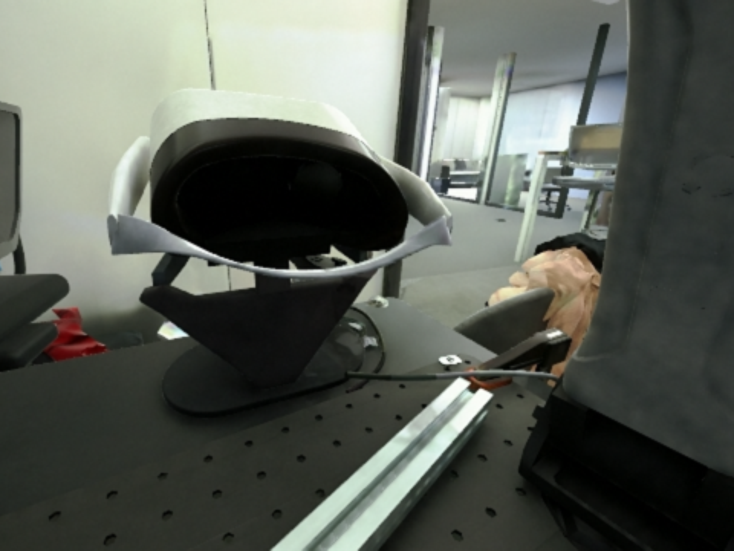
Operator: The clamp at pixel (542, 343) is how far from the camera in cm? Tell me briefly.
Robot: About 32 cm.
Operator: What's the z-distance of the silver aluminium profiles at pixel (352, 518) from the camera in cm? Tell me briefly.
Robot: It's roughly 16 cm from the lens.
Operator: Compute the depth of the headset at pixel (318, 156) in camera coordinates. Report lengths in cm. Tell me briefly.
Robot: Approximately 22 cm.
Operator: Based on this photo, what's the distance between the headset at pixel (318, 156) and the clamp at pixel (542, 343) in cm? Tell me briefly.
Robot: I'd say 24 cm.
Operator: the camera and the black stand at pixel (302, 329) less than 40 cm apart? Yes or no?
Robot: Yes.
